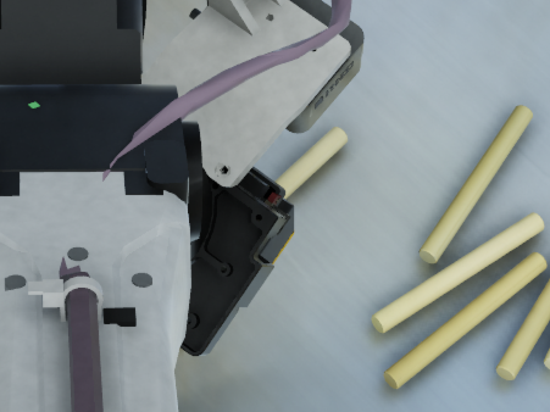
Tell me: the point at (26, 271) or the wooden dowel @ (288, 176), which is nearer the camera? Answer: The closer one is the point at (26, 271).
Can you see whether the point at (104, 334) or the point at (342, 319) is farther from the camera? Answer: The farther one is the point at (342, 319).
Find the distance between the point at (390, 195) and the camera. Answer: That's 93 cm.
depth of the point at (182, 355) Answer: It's about 89 cm away.
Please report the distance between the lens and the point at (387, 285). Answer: Its depth is about 91 cm.
